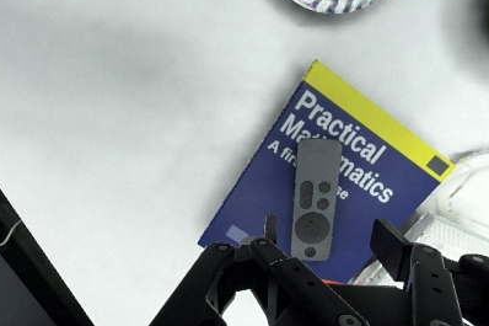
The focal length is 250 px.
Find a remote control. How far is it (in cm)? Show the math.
Pixel: (318, 219)
Edge pixels: (310, 260), (320, 138)
Apparent span = √((320 - 310)² + (260 - 138)²) = 122 px
Real span ≈ 13.8 cm
Depth = focal length × real span / apparent span = 250 × 13.8 / 122 = 28.3 cm
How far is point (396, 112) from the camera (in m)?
0.287
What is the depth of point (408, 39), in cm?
26.4
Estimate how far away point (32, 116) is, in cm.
30.3
